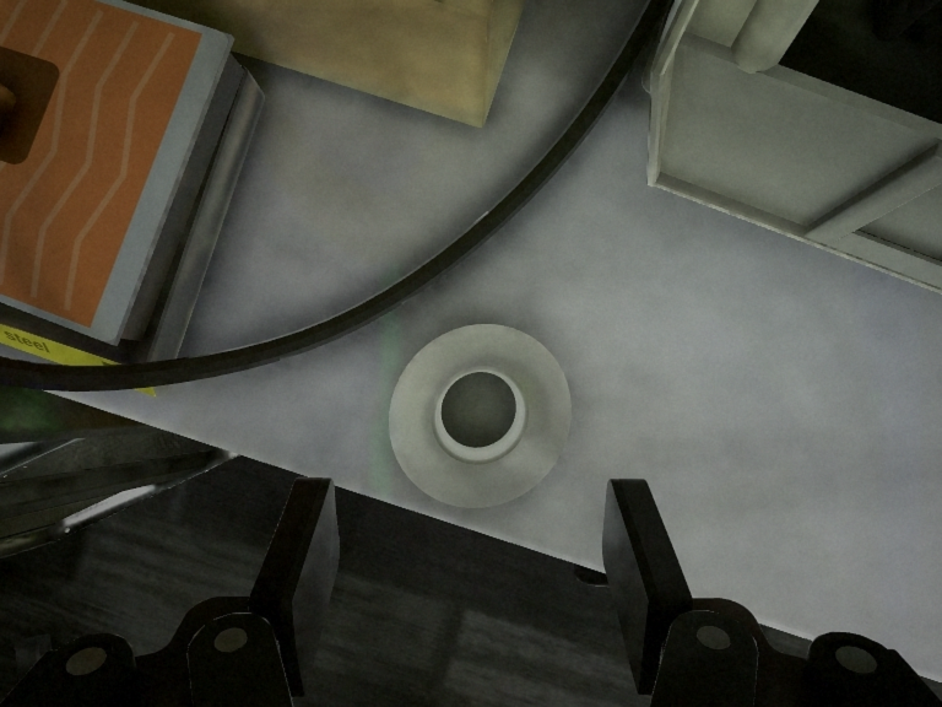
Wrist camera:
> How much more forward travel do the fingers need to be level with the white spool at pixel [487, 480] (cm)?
Approximately 1.6cm.
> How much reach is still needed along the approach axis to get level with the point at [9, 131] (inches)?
I'd say 2.1in.
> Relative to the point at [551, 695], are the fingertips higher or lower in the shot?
The fingertips are higher in the shot.
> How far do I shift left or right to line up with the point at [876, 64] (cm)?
9.2cm right to line up with the point at [876, 64].
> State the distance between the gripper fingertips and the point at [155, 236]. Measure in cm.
I'd put it at 9.6cm.
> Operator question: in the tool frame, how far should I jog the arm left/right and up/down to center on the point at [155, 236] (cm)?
Aligning the claw with the point at [155, 236] in the tool frame takes 7.5cm left and 4.4cm up.
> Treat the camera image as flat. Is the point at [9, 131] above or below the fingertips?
In the camera image, the point at [9, 131] is above the fingertips.
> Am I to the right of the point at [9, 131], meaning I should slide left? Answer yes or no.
yes
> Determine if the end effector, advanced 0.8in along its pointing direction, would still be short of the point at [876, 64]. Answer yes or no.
yes
